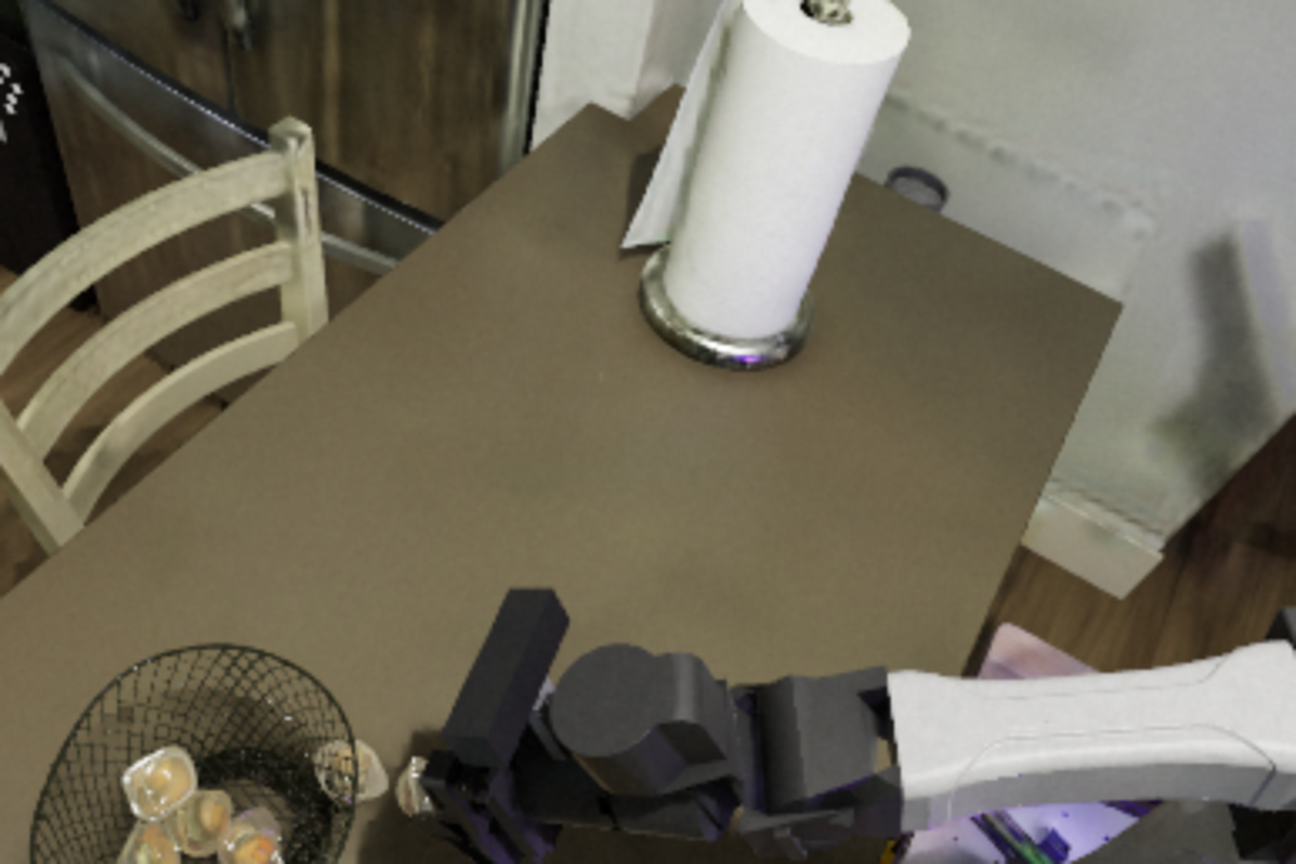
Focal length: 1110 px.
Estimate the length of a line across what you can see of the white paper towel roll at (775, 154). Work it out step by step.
True size ≈ 16.7 cm
Edge pixels: (676, 114), (848, 184)
Size in pixels = √((848 − 676)² + (184 − 114)²) = 186 px
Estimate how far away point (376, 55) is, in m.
1.315
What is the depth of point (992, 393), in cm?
112.2
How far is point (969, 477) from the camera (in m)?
1.049
